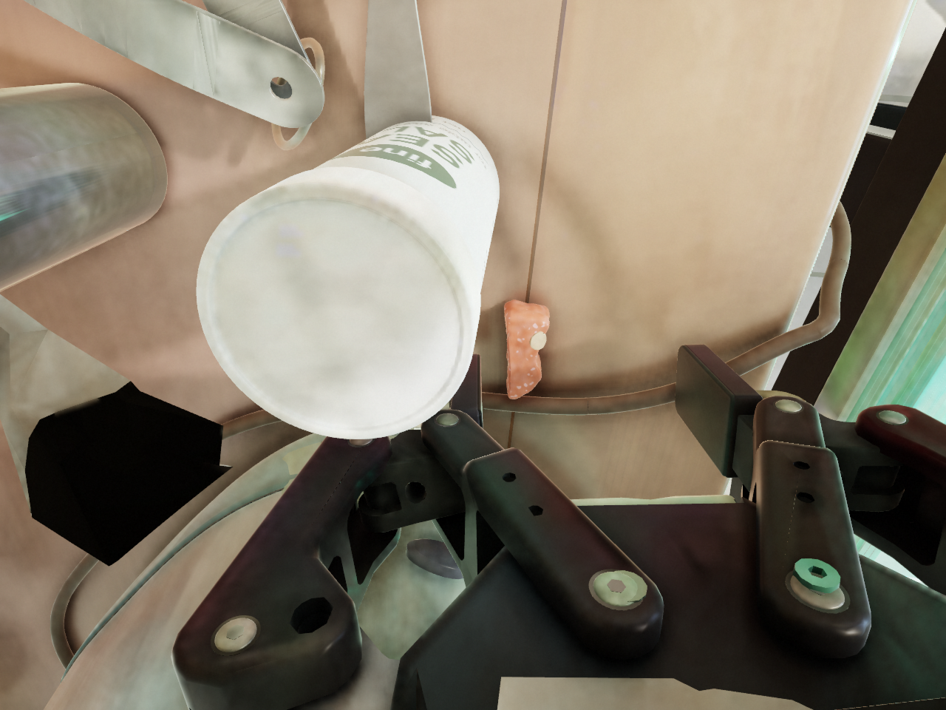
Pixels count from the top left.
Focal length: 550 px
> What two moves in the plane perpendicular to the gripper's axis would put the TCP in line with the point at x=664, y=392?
Aligning the claw with the point at x=664, y=392 in the tool frame takes 31 mm to the right and 10 mm down.
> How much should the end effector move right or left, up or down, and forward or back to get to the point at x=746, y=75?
Shift 39 mm to the right, 81 mm up and 6 mm forward.
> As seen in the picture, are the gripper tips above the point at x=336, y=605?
Yes.
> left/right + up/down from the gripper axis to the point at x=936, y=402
The in-plane displacement from the gripper axis to the point at x=936, y=402 amounts to 214 mm to the right and 68 mm down.
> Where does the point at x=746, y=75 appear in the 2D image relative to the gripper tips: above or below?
In the 2D image, the point at x=746, y=75 is above the gripper tips.
